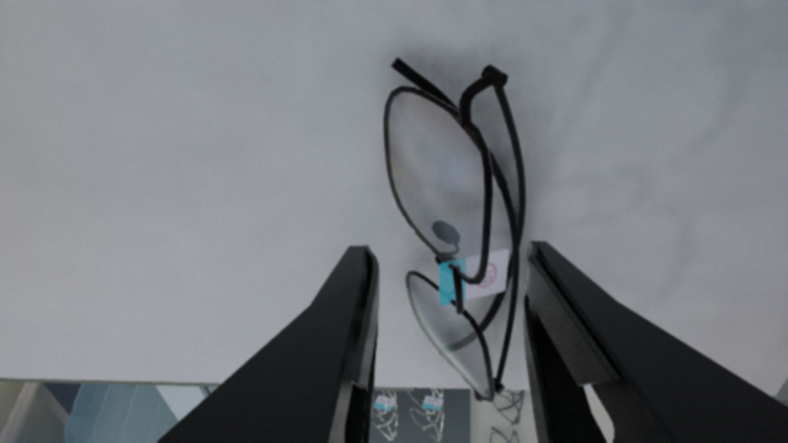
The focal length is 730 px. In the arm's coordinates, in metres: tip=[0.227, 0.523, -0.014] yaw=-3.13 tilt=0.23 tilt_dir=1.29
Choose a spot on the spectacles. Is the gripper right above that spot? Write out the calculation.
Spectacles: pixel (419, 123)
Going straight down, the gripper lands at: (452, 214)
Gap right in the image ≈ -0.009 m
Gap up in the image ≈ 0.018 m
Image right, in the arm's axes = (cos(yaw), sin(yaw)) = (cos(-3.13), sin(-3.13)) = (-1.000, -0.012)
Image up, in the arm's axes = (-sin(yaw), cos(yaw)) = (0.012, -1.000)
Move = gap right × image right + gap up × image up = -0.009 × (-1.000, -0.012) + 0.018 × (0.012, -1.000) = (0.009, -0.018) m
Target = tip + move = (0.227, 0.523) + (0.009, -0.018) = (0.236, 0.505) m
Length of the move = √(0.009² + (-0.018)²) = 0.02012 m
Lined up (within 0.02 m)? 0.02012 ≥ 0.02, so no
